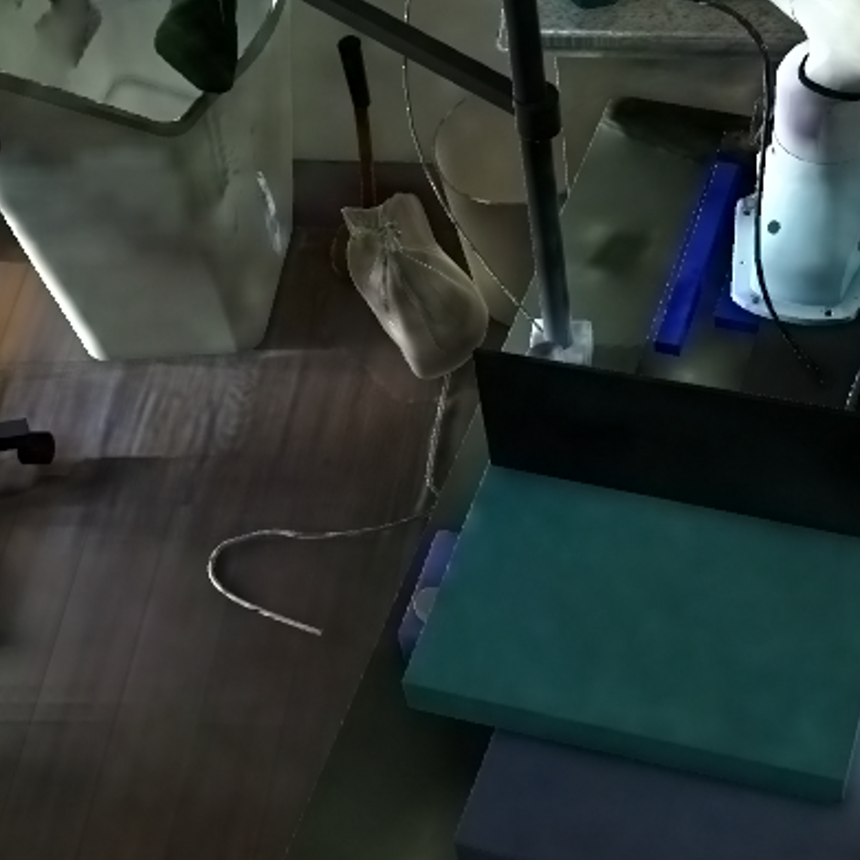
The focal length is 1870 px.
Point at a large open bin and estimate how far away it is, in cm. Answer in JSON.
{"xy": [108, 181], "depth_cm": 273.2}
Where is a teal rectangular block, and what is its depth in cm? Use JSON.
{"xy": [597, 526], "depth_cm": 175.6}
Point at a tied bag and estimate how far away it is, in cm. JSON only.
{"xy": [399, 295], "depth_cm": 292.4}
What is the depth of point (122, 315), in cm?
303.0
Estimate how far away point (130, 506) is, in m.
2.96
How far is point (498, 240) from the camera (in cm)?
293.7
